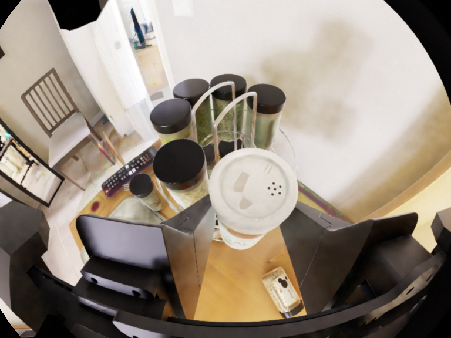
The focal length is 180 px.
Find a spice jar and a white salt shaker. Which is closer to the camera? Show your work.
Spice jar: pixel (288, 298), depth ≈ 23.3 cm
White salt shaker: pixel (244, 178), depth ≈ 8.3 cm
Compare the depths: 8.3 < 23.3
Answer: white salt shaker
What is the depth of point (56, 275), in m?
0.928
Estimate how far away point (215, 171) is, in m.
0.083
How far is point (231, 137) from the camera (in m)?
0.256
